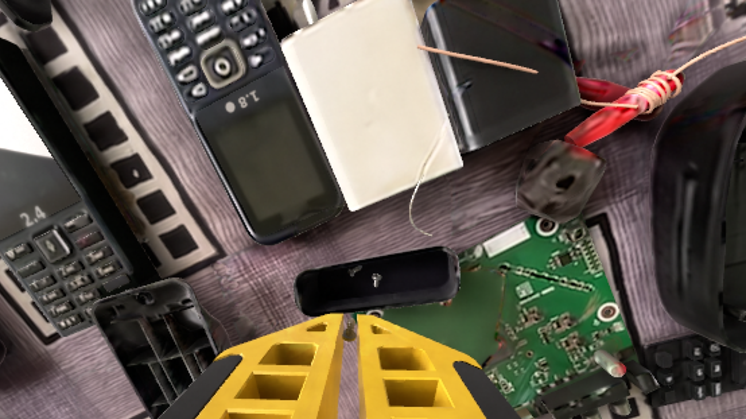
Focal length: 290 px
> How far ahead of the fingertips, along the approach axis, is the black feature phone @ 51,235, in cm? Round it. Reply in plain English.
Counting only the direction the gripper points, the black feature phone @ 51,235 is ahead of the jaw tips by 5 cm.
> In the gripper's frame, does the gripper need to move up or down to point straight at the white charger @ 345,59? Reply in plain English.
For pointing at the white charger @ 345,59, the required vertical shift in the gripper frame is up.
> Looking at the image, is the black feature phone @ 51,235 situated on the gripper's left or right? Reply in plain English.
Horizontally, the black feature phone @ 51,235 is offset from the gripper to the left.
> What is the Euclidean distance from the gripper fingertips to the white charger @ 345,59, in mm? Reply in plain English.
Measured at the fingertips, my distance to the white charger @ 345,59 is 94 mm.
